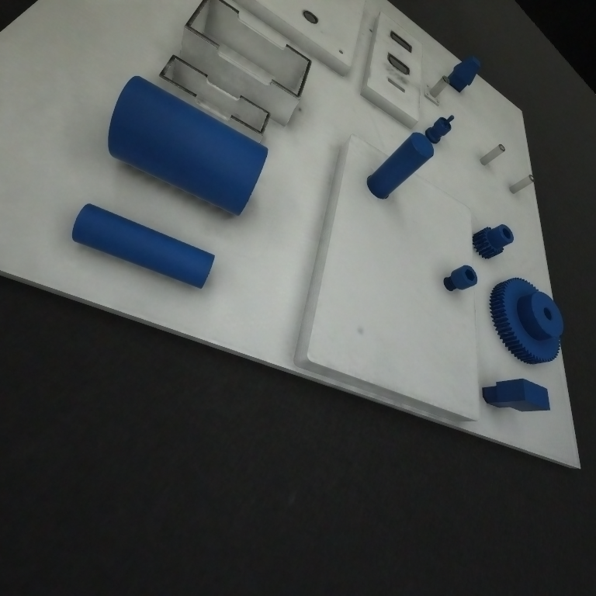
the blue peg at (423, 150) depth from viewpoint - 172 millimeters
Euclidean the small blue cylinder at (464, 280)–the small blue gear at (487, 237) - 83 millimeters
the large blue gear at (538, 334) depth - 226 millimeters
